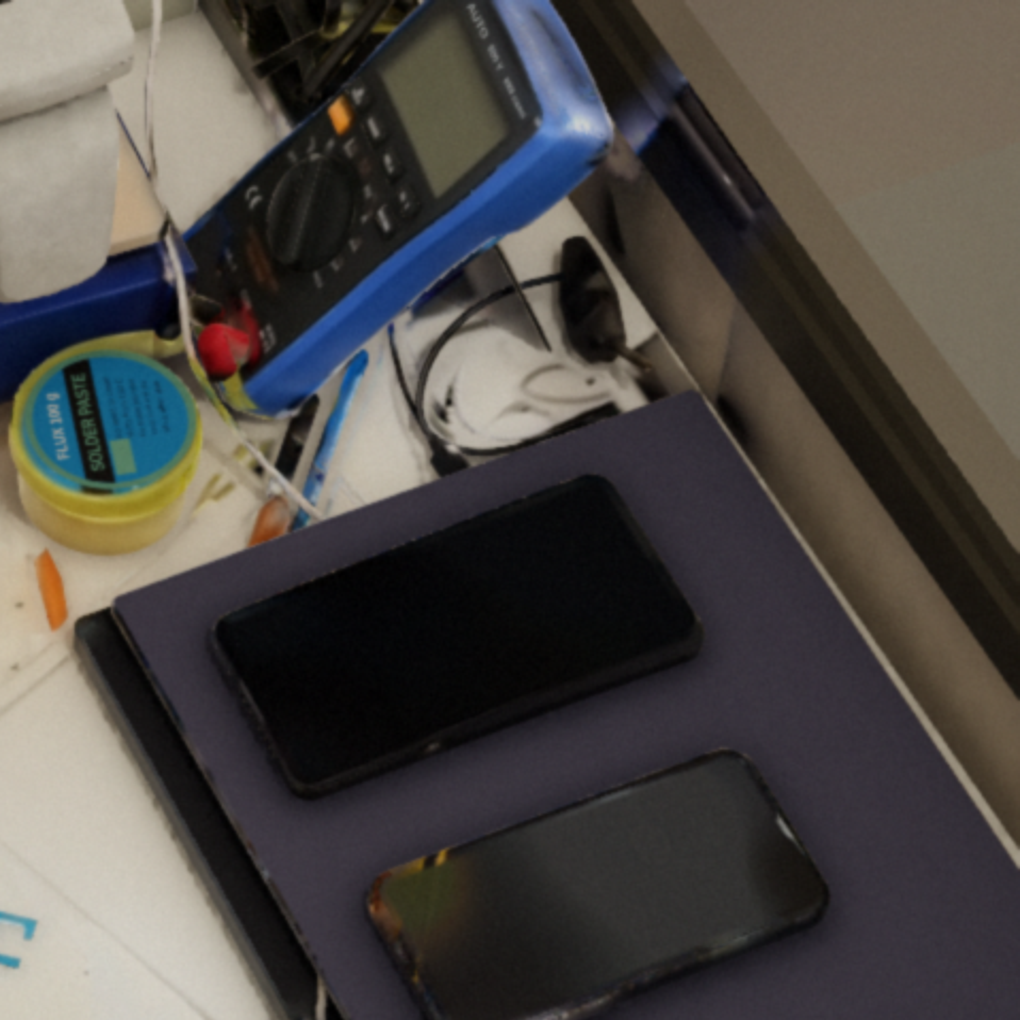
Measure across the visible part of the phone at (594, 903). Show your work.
Real size ≈ 14.5 cm
Endpoints: (404, 974), (794, 829)
Apparent size = √((794 − 404)² + (974 − 829)²) = 416 px
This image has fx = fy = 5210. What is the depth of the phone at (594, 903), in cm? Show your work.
Distance = focal length × real size ÷ apparent size = 5210 × 14.5 ÷ 416 = 181.6 cm
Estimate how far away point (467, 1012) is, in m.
1.693
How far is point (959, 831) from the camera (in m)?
1.764
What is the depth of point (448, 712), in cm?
176.6
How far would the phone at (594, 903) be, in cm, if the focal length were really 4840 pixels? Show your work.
Distance = focal length × real size ÷ apparent size = 4840 × 14.5 ÷ 416 = 168.7 cm
